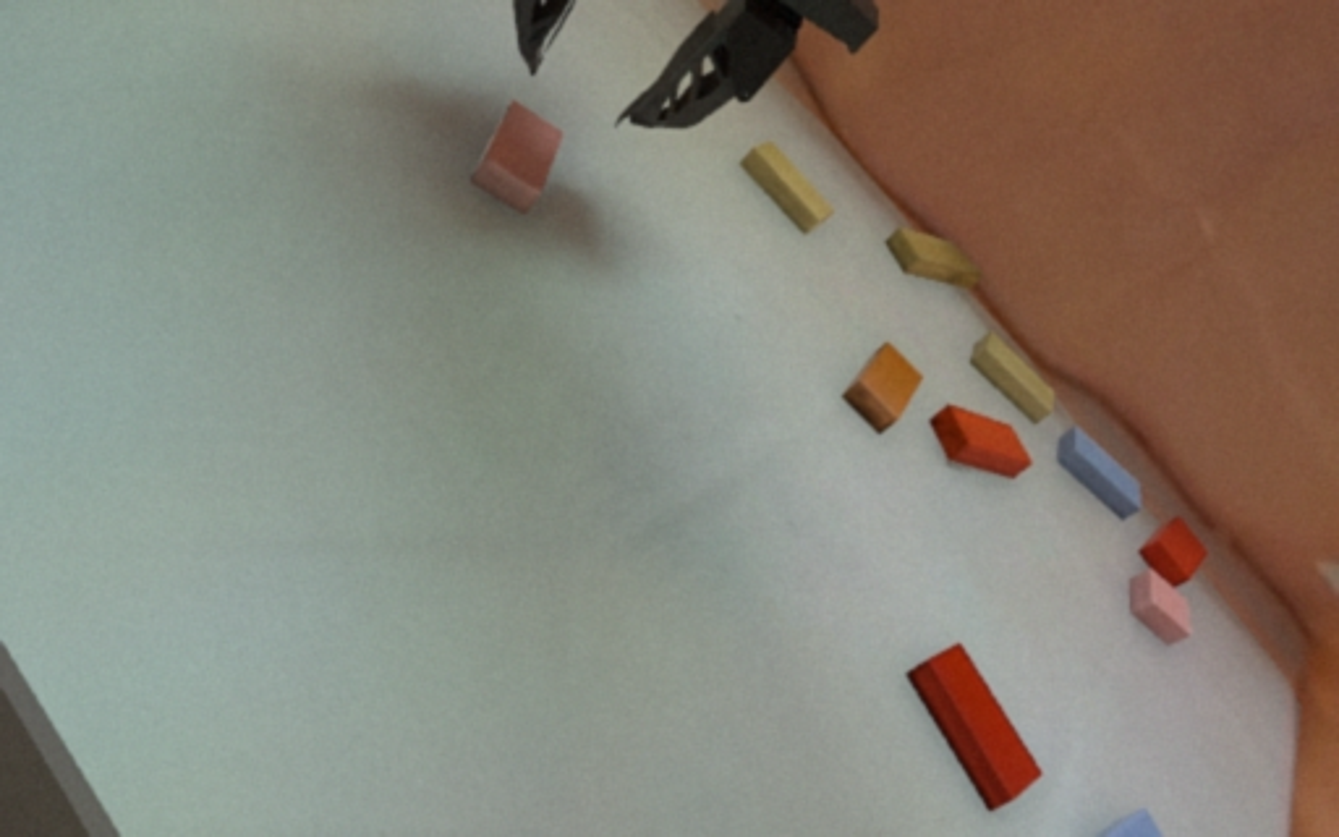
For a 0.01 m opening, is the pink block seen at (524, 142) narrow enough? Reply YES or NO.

NO

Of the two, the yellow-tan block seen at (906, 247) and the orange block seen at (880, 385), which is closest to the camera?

the orange block

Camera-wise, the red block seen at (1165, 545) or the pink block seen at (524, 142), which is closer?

the pink block

